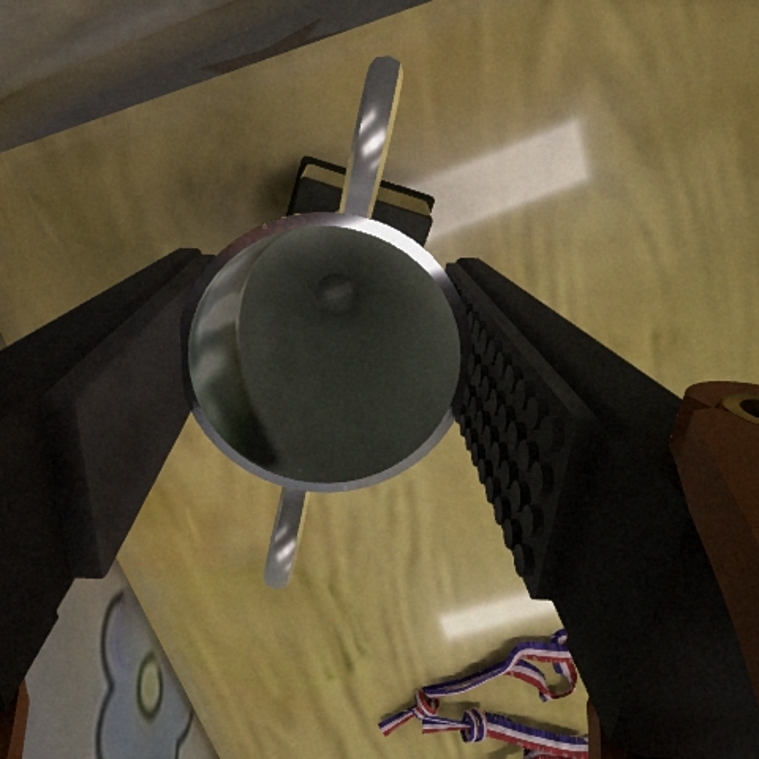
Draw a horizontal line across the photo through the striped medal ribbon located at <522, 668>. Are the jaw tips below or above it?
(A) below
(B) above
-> (B)
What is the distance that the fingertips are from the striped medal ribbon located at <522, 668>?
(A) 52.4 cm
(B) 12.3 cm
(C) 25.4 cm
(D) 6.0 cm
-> (C)
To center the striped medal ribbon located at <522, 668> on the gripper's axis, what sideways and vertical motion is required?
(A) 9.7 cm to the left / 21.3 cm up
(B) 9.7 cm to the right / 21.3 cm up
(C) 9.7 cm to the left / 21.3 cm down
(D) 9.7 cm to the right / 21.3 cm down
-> (D)
